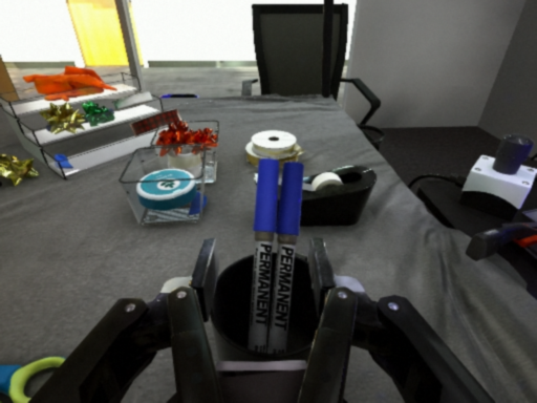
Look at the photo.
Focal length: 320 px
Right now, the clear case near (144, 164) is three hundred fifty-four millimetres from the gripper tips.
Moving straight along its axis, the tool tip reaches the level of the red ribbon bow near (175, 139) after three hundred twenty-eight millimetres.
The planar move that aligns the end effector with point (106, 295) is one hundred sixty-nine millimetres to the left and one hundred thirty-nine millimetres down.
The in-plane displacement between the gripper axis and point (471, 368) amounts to one hundred seventy-three millimetres to the right and one hundred forty-three millimetres down.
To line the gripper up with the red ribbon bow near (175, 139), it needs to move one hundred thirty-nine millimetres to the left.
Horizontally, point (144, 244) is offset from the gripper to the left.
